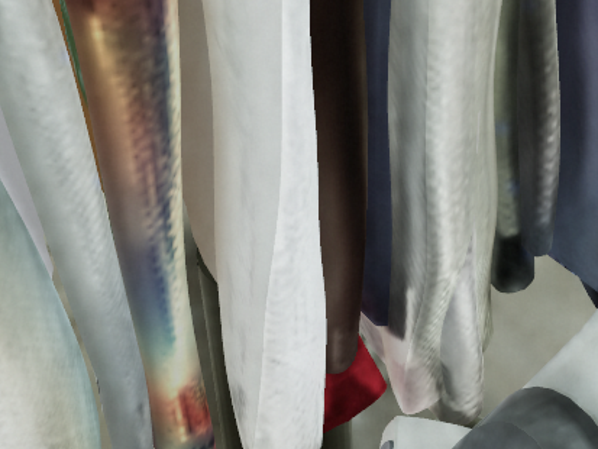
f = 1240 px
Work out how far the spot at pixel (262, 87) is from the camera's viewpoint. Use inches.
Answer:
About 17.0 inches
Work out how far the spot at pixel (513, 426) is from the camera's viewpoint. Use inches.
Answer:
About 10.5 inches
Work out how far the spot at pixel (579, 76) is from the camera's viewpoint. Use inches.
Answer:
About 22.7 inches
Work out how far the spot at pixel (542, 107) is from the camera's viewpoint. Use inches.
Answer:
About 21.5 inches
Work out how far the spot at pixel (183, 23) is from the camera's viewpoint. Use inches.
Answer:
About 22.0 inches
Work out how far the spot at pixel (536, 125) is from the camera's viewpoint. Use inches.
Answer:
About 21.8 inches
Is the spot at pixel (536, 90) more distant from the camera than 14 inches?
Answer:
Yes
